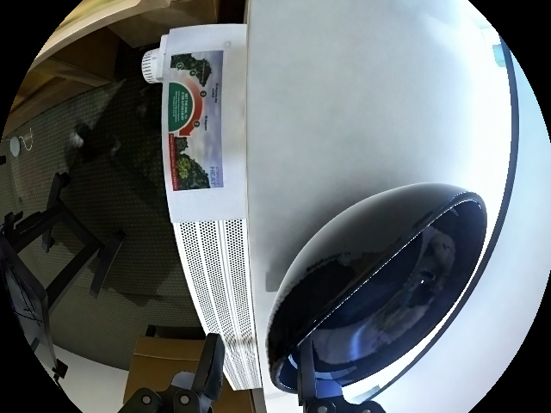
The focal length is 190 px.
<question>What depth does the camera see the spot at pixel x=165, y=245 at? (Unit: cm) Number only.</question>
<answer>88.9</answer>
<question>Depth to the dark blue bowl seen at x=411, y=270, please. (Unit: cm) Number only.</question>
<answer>15.7</answer>
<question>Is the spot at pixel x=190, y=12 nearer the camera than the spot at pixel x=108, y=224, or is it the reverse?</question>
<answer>spot at pixel x=190, y=12</answer>
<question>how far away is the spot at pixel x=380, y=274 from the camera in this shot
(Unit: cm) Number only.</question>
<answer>14.5</answer>
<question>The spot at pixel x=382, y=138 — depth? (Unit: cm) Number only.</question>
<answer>11.8</answer>
